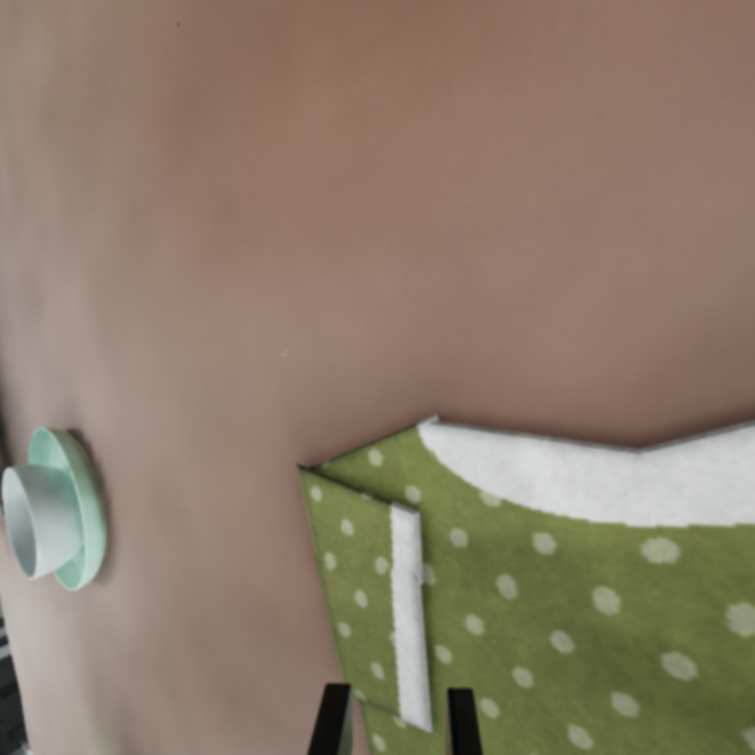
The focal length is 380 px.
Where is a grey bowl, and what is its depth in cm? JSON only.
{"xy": [40, 508], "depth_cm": 36.9}
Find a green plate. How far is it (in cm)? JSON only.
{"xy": [43, 446], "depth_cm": 45.7}
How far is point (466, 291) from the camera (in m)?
0.154
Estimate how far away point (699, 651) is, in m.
0.119
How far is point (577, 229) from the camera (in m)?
0.130
